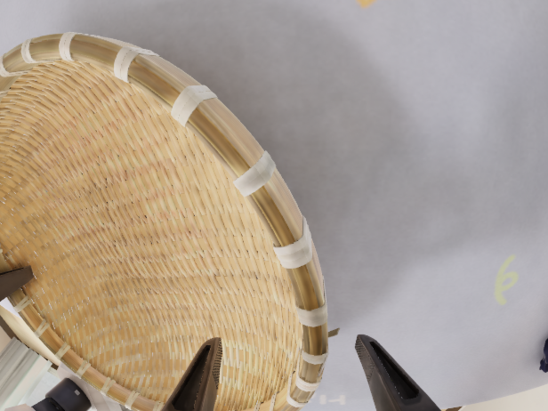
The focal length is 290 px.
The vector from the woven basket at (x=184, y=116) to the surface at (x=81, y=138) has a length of 13.7 cm.
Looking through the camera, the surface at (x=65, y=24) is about 13.5 cm away.
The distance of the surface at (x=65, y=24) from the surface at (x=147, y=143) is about 11.6 cm.
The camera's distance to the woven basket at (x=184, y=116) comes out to 7.5 cm.
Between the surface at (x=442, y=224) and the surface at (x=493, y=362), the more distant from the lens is the surface at (x=493, y=362).
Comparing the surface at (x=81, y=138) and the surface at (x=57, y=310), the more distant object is the surface at (x=57, y=310).
